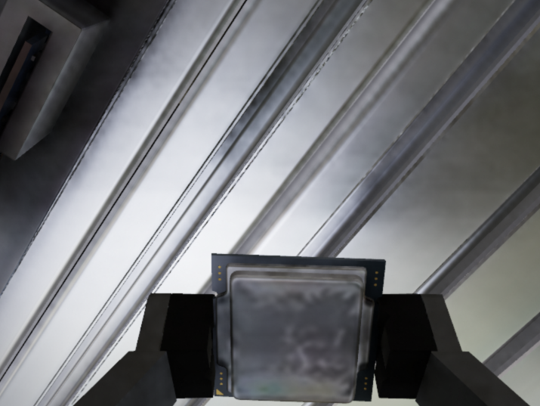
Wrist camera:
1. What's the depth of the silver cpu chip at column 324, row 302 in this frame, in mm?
It's 112 mm away.
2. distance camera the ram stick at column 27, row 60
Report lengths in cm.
I'd estimate 10.7 cm.
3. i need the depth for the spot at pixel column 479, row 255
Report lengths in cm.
Estimated at 16.9 cm.
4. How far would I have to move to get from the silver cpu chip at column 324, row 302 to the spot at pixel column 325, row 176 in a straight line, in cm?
About 5.2 cm, straight-line.
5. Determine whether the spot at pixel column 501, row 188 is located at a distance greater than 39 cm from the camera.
No.
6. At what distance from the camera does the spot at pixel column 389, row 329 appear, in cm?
Somewhere near 10.9 cm.
